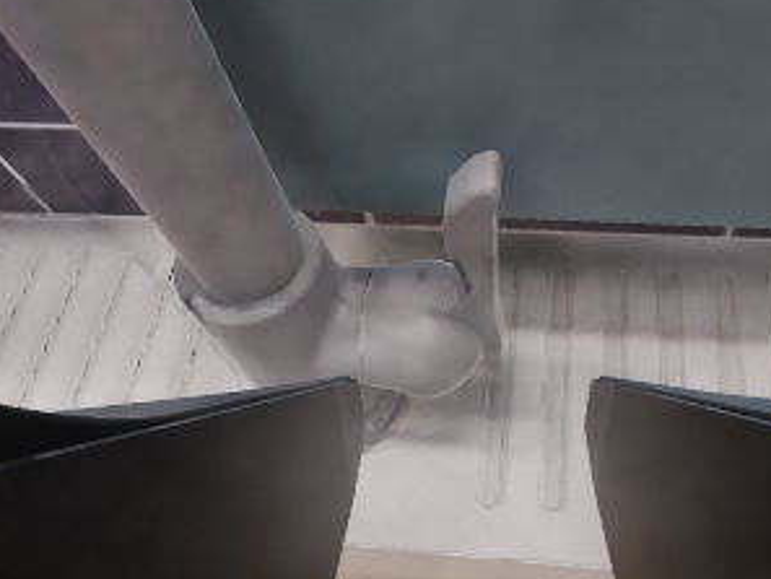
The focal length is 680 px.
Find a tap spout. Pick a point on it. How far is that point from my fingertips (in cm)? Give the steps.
Where the fingertips would meet: at (474, 400), depth ≈ 10.9 cm
Tap spout: at (118, 61), depth ≈ 9.5 cm
Forward = object depth - fingertip depth = 9.5 - 10.9 = -1.4 cm
Right of the fingertips ≈ -5.0 cm
Down from the fingertips ≈ -4.9 cm
Total distance = √(forward² + right² + down²) = √((-1.4)² + (-5.0)² + (-4.9)²) = 7.1 cm
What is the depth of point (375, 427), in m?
0.208
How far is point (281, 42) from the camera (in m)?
0.133
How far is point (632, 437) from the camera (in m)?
0.081
